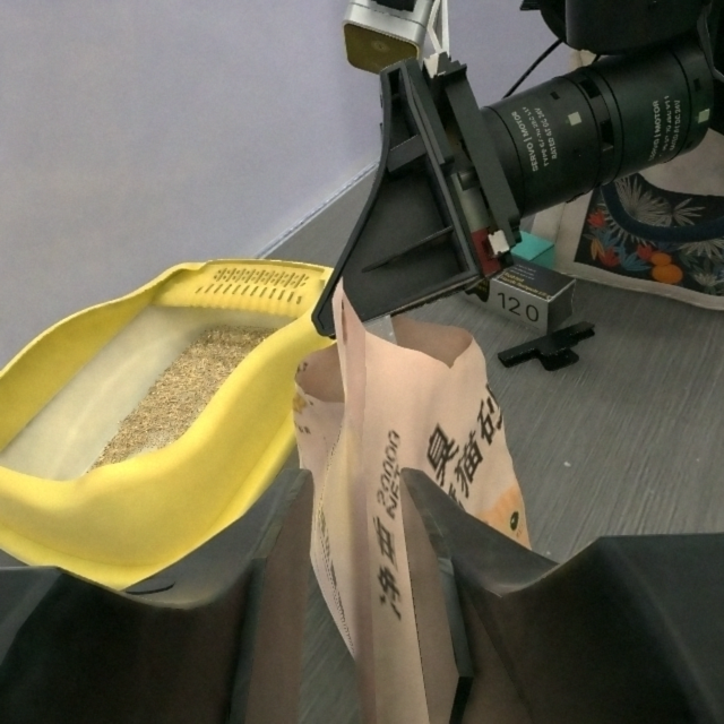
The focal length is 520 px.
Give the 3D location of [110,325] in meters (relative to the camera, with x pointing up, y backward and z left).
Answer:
(0.039, -0.554, 0.269)

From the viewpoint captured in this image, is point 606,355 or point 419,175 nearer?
point 419,175

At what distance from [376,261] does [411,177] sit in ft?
0.142

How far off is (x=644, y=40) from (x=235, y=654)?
0.845 feet

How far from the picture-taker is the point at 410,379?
0.220 m

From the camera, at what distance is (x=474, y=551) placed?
8.2 cm

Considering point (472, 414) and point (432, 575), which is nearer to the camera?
point (432, 575)

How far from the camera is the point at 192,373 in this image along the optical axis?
60.7cm

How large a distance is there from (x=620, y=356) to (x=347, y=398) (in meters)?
0.450

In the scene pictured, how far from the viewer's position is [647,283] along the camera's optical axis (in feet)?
1.804

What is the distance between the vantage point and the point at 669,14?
0.204 meters

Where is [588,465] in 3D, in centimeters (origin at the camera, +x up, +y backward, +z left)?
(-8.6, -42.8, -18.8)

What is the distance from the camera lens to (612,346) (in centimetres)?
51.3

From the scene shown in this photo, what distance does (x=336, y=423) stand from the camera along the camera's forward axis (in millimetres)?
267

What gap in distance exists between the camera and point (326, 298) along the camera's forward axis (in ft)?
0.811

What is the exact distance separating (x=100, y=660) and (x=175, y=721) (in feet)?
0.061

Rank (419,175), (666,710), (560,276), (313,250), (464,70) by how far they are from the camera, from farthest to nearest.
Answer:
(313,250) > (560,276) > (419,175) > (464,70) > (666,710)

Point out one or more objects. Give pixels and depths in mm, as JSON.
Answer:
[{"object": "black plastic clip", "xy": [561, 353], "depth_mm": 517}]
